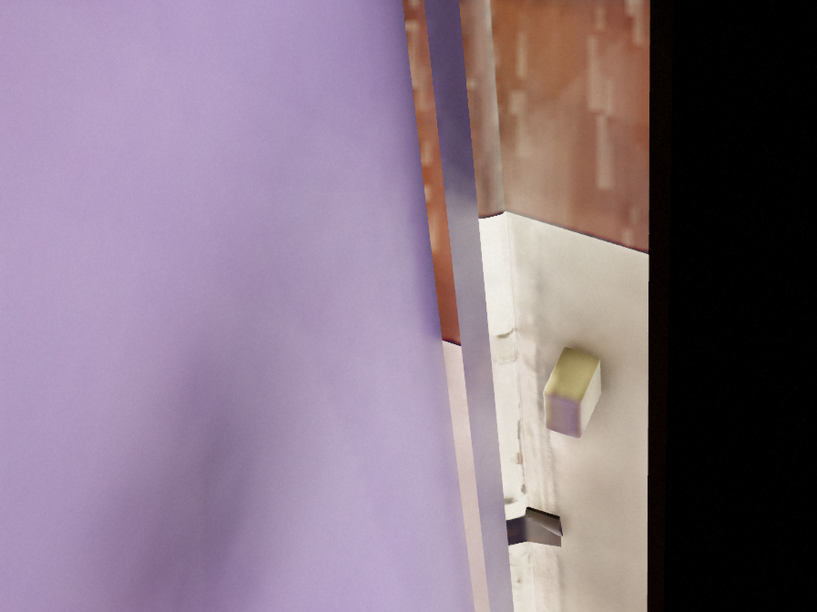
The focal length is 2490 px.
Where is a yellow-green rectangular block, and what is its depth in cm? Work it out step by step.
Location: (565, 409)
Opposite edges: (554, 431), (589, 354)
Span in pixels = sqrt((589 - 554)^2 + (431 - 354)^2) = 85 px
Physical span: about 2.7 cm
Depth = focal length * physical span / span in pixels = 2490 * 2.7 / 85 = 79.1 cm
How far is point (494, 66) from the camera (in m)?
0.655
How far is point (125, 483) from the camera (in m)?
0.497
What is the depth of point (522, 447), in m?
0.819
